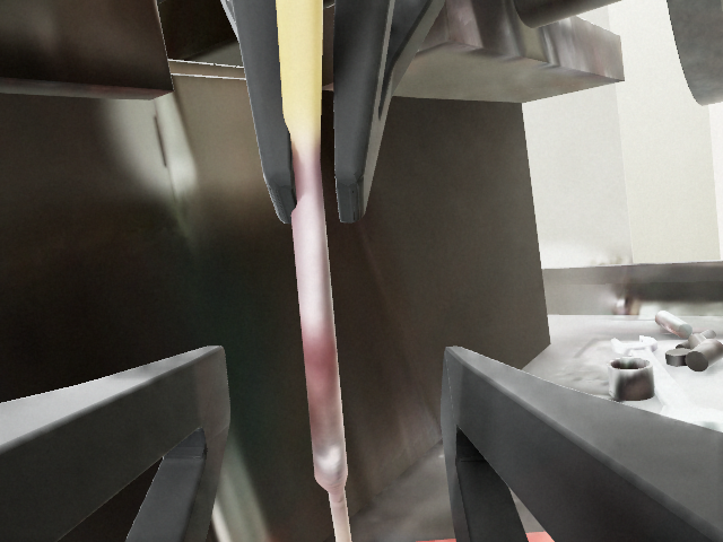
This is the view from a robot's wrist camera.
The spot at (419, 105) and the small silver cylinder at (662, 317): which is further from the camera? the small silver cylinder at (662, 317)
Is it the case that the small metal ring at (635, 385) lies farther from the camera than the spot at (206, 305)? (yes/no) yes
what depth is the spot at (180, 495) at 7.7 centimetres
